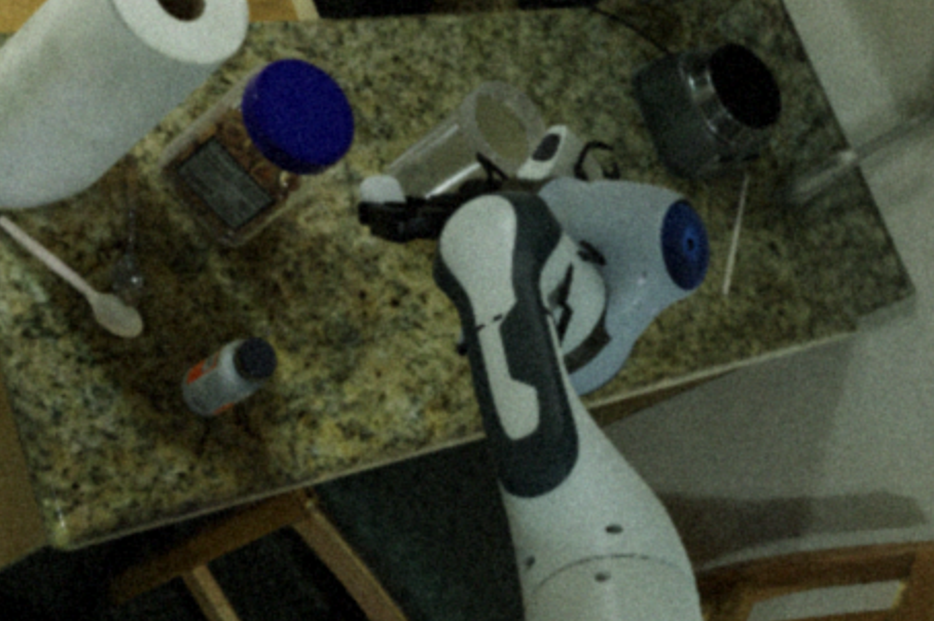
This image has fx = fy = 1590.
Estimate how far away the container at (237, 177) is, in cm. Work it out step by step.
Physical span ≈ 12.0 cm
Edges: (207, 111), (287, 207)
Span in the image = √((287 - 207)² + (207 - 111)²) = 125 px
Distance from the camera = focal length · physical span / span in the image = 1590 · 12.0 / 125 = 152.6 cm
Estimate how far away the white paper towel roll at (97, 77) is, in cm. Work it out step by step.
Physical span ≈ 14.4 cm
Edges: (34, 14), (150, 130)
Span in the image = √((150 - 34)² + (130 - 14)²) = 164 px
Distance from the camera = focal length · physical span / span in the image = 1590 · 14.4 / 164 = 139.6 cm
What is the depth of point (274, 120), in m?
1.50
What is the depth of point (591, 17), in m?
2.11
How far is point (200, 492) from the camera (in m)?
1.48
